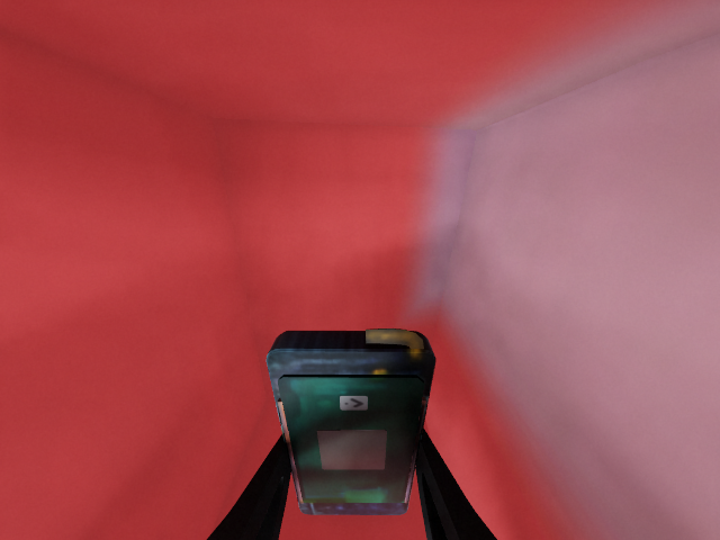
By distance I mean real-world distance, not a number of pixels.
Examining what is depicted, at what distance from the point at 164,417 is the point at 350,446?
7.5 centimetres

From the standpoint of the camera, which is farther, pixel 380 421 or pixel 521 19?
pixel 380 421

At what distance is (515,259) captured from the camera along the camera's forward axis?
82 mm

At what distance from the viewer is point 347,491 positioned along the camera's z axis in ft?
0.328

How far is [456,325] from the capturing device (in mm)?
128

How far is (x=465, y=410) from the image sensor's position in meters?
0.116

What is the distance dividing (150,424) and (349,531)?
120 mm

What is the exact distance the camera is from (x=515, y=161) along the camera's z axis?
0.275 feet

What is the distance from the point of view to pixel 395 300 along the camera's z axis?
5.94 inches

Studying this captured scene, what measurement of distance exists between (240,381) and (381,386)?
0.385 ft

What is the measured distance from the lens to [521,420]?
0.077 meters

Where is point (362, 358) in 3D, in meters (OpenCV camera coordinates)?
(0.001, 0.028, 0.069)

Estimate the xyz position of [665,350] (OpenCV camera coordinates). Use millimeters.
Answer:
(60, 16, 42)

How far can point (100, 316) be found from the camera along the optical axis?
0.063m

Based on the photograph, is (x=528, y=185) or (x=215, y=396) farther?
(x=215, y=396)

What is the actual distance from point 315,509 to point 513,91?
0.631 feet

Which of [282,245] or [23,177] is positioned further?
[282,245]
